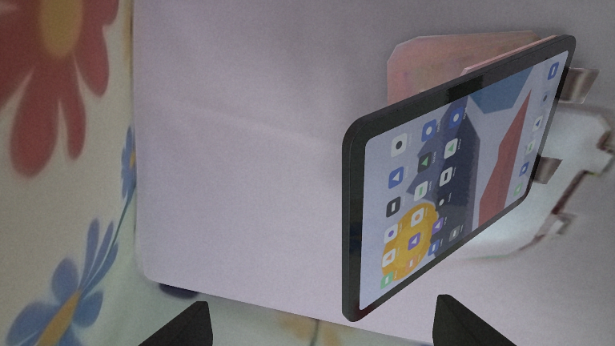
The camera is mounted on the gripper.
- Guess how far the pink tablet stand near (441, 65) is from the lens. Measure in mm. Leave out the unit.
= 302
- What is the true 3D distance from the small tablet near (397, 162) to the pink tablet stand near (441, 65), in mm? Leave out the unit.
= 132
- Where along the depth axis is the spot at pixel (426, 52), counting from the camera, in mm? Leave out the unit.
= 299
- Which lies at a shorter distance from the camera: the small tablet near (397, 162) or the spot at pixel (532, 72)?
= small tablet near (397, 162)
